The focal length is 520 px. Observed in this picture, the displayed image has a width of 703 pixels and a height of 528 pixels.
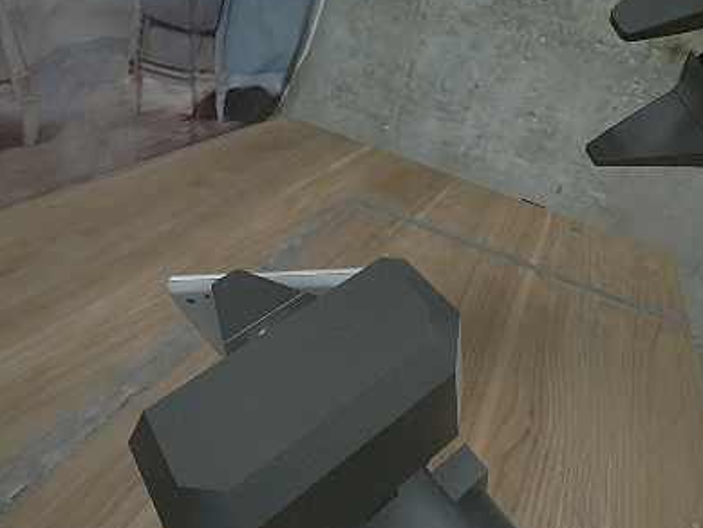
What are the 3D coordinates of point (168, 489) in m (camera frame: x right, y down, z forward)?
(-0.028, 0.035, 0.090)

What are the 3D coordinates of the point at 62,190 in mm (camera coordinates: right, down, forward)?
(-317, -83, 639)

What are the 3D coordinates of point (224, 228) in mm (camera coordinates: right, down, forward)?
(-142, -41, 631)

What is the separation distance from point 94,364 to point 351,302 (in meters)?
0.39

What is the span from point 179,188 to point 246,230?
11.9cm

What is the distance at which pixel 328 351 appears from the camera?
3.84 inches

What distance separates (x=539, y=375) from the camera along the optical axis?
1.650 feet

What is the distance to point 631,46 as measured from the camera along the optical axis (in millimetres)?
716

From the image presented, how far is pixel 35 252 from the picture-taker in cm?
54.0

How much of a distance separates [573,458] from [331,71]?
30.53 inches

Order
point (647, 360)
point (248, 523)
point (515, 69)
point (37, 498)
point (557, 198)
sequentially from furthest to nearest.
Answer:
point (557, 198) > point (515, 69) > point (647, 360) > point (37, 498) > point (248, 523)

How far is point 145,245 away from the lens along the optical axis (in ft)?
1.90

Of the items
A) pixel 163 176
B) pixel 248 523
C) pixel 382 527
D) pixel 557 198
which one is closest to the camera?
pixel 248 523

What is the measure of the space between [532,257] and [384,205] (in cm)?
22.5

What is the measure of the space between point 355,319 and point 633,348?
0.57 metres

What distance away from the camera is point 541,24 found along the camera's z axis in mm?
763

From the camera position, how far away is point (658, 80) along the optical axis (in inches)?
28.24

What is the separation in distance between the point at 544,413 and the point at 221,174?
0.52m

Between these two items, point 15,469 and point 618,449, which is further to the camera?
point 618,449

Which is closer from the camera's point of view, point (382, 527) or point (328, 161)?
point (382, 527)

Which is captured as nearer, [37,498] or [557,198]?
[37,498]

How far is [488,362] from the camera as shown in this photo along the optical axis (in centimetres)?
50.7

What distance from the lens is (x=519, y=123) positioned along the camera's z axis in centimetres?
83.9
